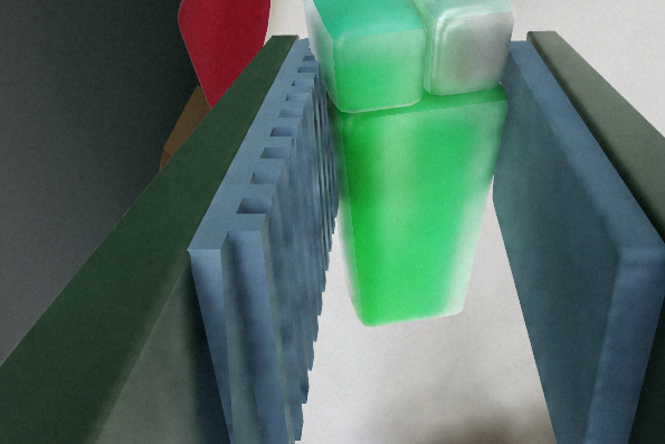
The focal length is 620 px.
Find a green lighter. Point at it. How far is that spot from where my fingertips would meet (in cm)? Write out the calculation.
Where the fingertips would meet: at (411, 125), depth ≈ 8.2 cm
Green lighter: at (449, 50), depth ≈ 6.5 cm
Forward = object depth - fingertip depth = 6.5 - 8.2 = -1.7 cm
Right of the fingertips ≈ 0.3 cm
Down from the fingertips ≈ -0.6 cm
Distance = √(forward² + right² + down²) = √((-1.7)² + 0.3² + (-0.6)²) = 1.8 cm
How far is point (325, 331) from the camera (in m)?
0.371
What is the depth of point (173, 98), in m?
1.931
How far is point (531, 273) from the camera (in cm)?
6.1
